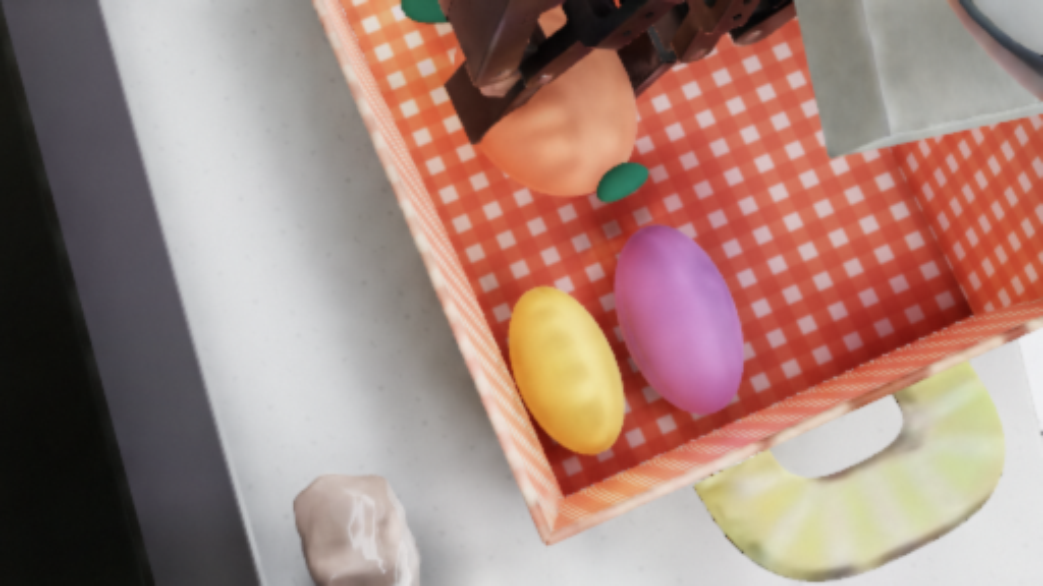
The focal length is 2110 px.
<question>Please tell me the depth of the plush tomato as seen from the camera. (Unit: millimetres)</question>
<answer>605 millimeters</answer>
<question>How far off is the plush plum from whoever took this picture? (Unit: millimetres)</question>
<answer>617 millimeters</answer>
<question>how wide would u say the plush lemon is
(Unit: millimetres)</question>
<answer>30 millimeters</answer>
<question>how long the plush lemon in real life
(Unit: millimetres)</question>
<answer>53 millimeters</answer>
<question>Could you tell me how long the plush plum is in the real world? (Unit: millimetres)</question>
<answer>59 millimeters</answer>
